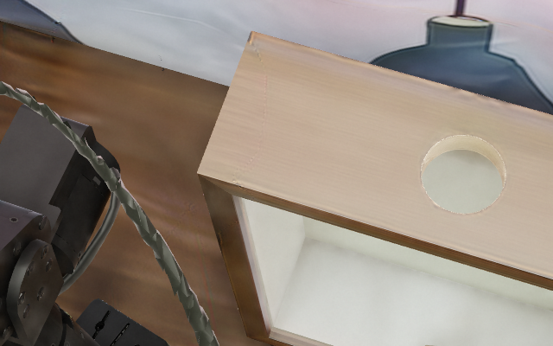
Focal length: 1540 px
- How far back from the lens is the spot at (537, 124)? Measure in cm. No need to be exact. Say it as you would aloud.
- sixty-seven centimetres
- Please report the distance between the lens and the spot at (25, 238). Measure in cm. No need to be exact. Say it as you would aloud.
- sixty-six centimetres
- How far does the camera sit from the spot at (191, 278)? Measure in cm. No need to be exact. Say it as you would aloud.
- ninety-four centimetres
